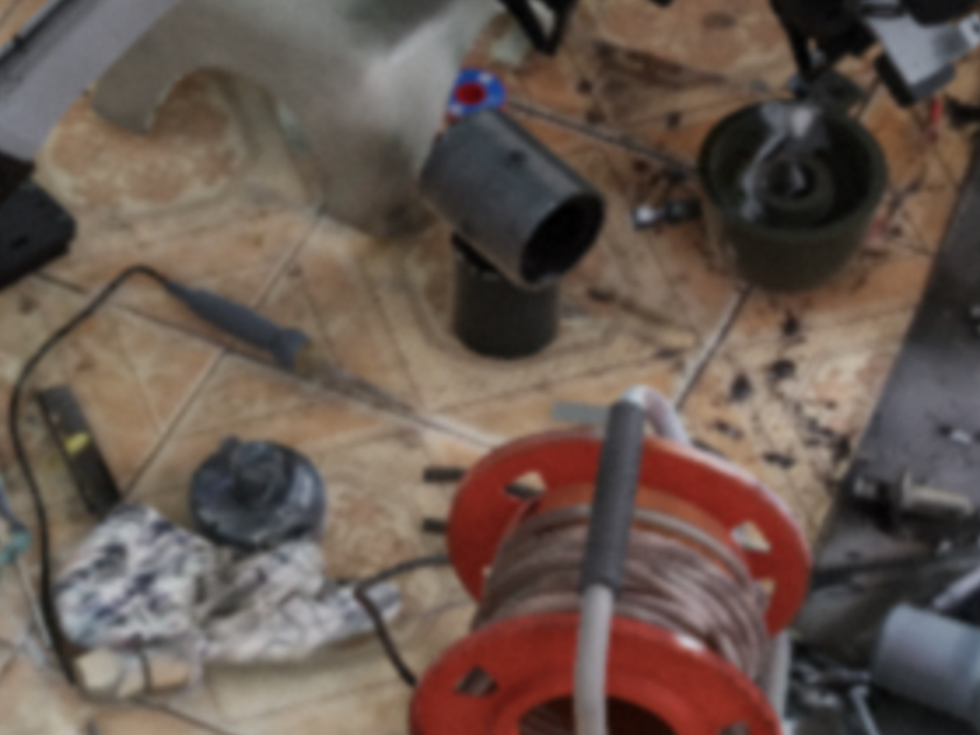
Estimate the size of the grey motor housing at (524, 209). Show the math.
Physical size ≈ 13.2 cm
Opposite edges: (438, 136), (583, 258)
Size in the image = sqrt((583 - 438)^2 + (258 - 136)^2) = 189 px
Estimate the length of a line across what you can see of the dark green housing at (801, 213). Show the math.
Physical size ≈ 13.7 cm
Opposite edges: (714, 126), (853, 265)
Size in the image = sqrt((853 - 714)^2 + (265 - 126)^2) = 197 px
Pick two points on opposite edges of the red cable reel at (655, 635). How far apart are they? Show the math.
Physical size ≈ 21.2 cm
Opposite edges: (469, 598), (790, 662)
Size in the image = sqrt((790 - 469)^2 + (662 - 598)^2) = 327 px
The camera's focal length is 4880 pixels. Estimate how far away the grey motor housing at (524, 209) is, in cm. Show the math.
Depth = focal length * physical size / size in the image = 4880 * 13.2 / 189 = 340.8 cm
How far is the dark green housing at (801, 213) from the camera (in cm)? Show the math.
Depth = focal length * physical size / size in the image = 4880 * 13.7 / 197 = 339.4 cm
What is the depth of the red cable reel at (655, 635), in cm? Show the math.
Depth = focal length * physical size / size in the image = 4880 * 21.2 / 327 = 316.4 cm
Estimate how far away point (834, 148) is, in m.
3.441
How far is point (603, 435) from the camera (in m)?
2.963
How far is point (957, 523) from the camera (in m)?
3.280
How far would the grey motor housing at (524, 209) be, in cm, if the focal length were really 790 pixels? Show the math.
Depth = focal length * physical size / size in the image = 790 * 13.2 / 189 = 55.2 cm
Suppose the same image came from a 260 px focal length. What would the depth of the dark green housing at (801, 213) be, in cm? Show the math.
Depth = focal length * physical size / size in the image = 260 * 13.7 / 197 = 18.1 cm
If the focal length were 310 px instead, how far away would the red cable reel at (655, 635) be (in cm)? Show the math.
Depth = focal length * physical size / size in the image = 310 * 21.2 / 327 = 20.1 cm
